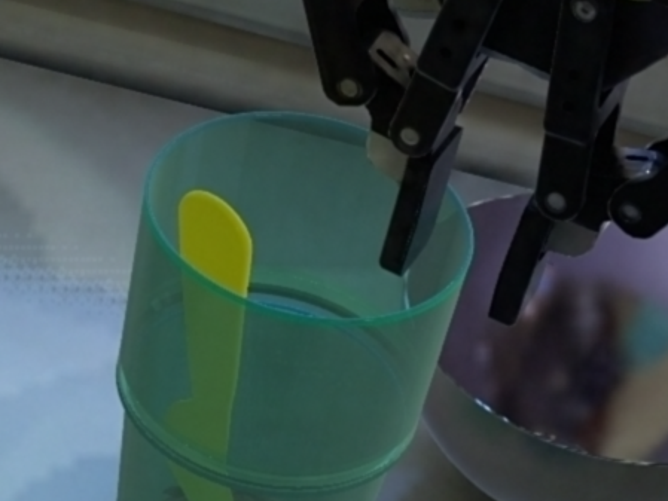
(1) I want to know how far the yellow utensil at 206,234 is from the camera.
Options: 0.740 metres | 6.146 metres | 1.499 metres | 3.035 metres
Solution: 0.740 metres
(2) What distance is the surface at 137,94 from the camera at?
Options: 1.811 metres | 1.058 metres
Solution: 1.058 metres
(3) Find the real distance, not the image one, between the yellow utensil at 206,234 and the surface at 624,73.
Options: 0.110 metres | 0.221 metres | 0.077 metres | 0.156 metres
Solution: 0.110 metres
